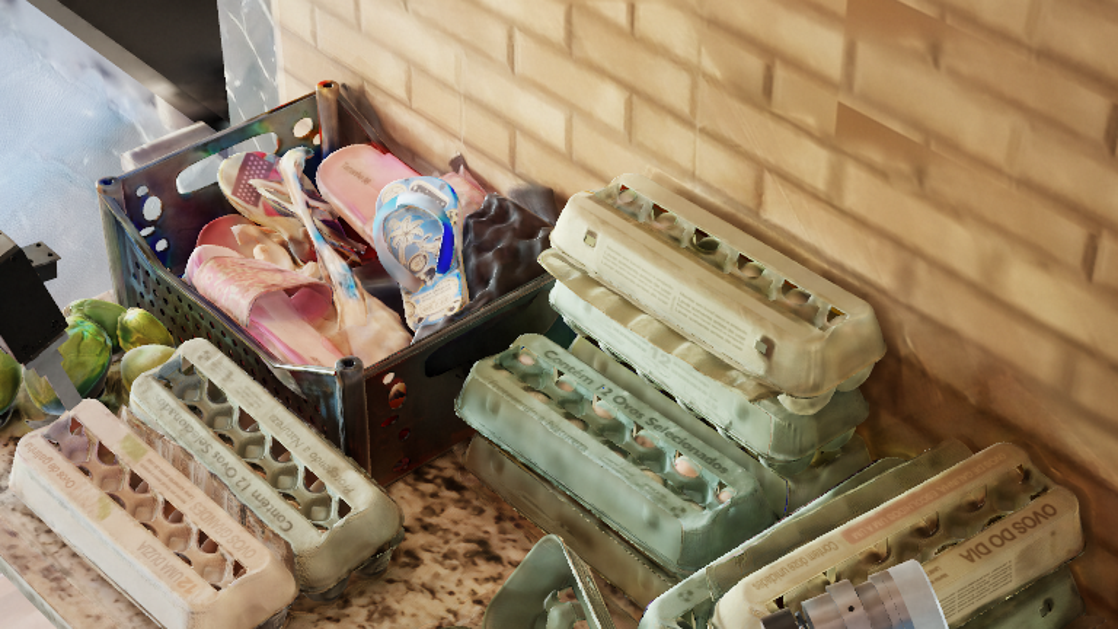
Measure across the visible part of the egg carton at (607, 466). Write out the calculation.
Real size ≈ 10.2 cm
Edges: (581, 503), (651, 407)
Size in pixels = √((651 − 581)² + (503 − 407)²) = 119 px
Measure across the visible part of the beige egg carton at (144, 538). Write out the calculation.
Real size ≈ 12.7 cm
Edges: (107, 582), (207, 468)
Size in pixels = √((207 − 107)² + (582 − 468)²) = 152 px
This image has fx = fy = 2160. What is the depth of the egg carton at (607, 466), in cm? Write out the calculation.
Distance from the camera = focal length × real size ÷ size in pixels = 2160 × 10.2 ÷ 119 = 185.1 cm
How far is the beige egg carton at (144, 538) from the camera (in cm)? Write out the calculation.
Distance from the camera = focal length × real size ÷ size in pixels = 2160 × 12.7 ÷ 152 = 180.5 cm
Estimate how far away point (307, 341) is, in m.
1.985
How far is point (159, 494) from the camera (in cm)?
181.1
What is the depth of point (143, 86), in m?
2.591
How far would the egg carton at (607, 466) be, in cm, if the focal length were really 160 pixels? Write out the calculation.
Distance from the camera = focal length × real size ÷ size in pixels = 160 × 10.2 ÷ 119 = 13.7 cm
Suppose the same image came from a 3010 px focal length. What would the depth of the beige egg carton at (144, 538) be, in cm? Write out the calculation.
Distance from the camera = focal length × real size ÷ size in pixels = 3010 × 12.7 ÷ 152 = 251.5 cm
